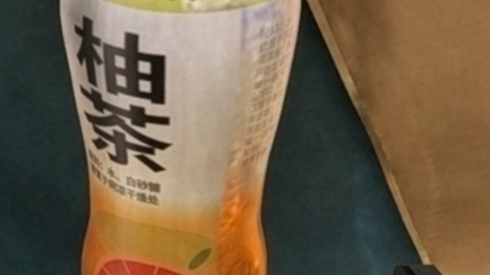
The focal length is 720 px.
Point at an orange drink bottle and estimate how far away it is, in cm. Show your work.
Position in the image: (198, 124)
Endpoints: (73, 89), (284, 95)
Span in pixels = sqrt((284 - 73)**2 + (95 - 89)**2) = 211 px
True span ~ 5.9 cm
Distance = focal length * true span / span in pixels = 720 * 5.9 / 211 = 20.1 cm
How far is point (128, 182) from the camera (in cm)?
21.1
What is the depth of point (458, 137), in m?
0.260
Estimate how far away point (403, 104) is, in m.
0.252
